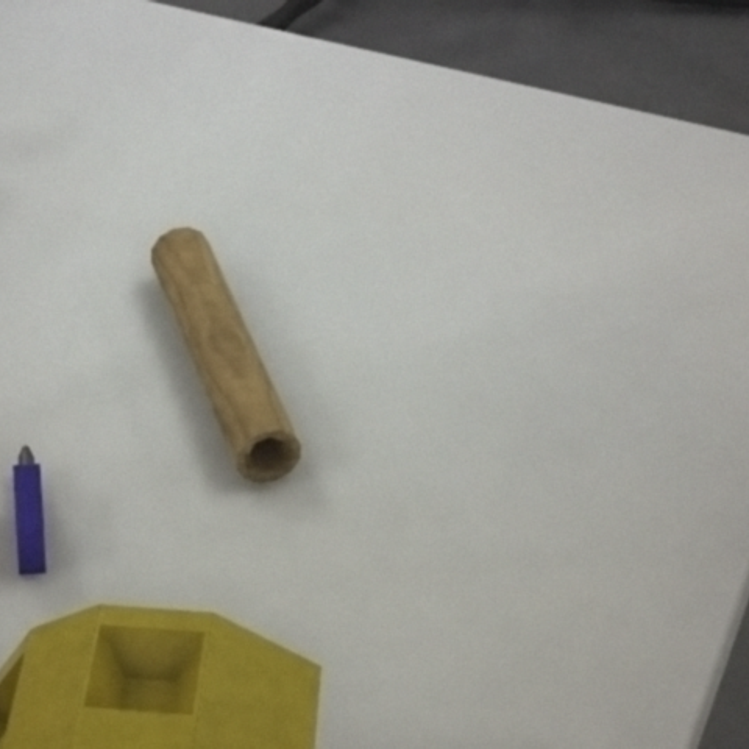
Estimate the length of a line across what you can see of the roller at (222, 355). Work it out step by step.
Actual size ≈ 1.8 cm
Opposite edges: (195, 368), (254, 341)
Apparent size = sqrt((254 - 195)^2 + (368 - 341)^2) = 65 px
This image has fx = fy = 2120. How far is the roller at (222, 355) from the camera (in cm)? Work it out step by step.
Depth = focal length * actual size / apparent size = 2120 * 1.8 / 65 = 58.7 cm
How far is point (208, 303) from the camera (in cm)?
60.9
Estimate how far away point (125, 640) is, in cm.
43.9
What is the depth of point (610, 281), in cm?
65.7
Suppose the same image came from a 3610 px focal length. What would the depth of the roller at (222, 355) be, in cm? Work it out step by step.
Depth = focal length * actual size / apparent size = 3610 * 1.8 / 65 = 100.0 cm
